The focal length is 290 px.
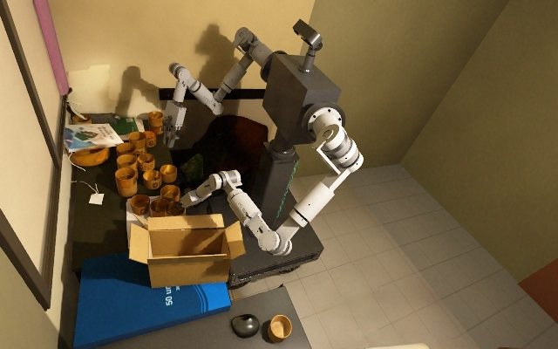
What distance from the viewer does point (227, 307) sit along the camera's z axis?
1.08m

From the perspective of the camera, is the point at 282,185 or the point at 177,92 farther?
the point at 282,185

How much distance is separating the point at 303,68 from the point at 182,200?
2.381ft

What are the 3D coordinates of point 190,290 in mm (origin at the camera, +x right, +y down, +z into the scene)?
(-332, 437, 1079)

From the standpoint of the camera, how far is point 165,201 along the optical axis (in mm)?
1342

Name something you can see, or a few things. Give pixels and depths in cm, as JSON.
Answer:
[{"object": "black mouse", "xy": [241, 325], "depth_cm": 105.2}, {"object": "blue box", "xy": [108, 290], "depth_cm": 101.1}, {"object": "white book", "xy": [105, 137], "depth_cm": 149.7}, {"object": "brown cardboard box", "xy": [187, 246], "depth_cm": 114.8}]

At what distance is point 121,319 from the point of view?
37.62 inches

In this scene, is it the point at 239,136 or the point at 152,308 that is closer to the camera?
the point at 152,308

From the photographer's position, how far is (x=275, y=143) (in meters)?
1.40

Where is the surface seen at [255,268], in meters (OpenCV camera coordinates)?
(-0.131, 0.530, 1.624)

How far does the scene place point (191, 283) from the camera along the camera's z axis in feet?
3.59

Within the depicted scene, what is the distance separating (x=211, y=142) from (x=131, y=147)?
708mm

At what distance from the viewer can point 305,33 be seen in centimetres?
104.4

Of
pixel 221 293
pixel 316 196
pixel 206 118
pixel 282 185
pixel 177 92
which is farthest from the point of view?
pixel 206 118

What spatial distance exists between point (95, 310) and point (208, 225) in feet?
1.48

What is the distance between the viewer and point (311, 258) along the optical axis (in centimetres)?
187.3

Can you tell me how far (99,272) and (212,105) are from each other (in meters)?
0.92

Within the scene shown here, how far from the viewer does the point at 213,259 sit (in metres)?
0.99
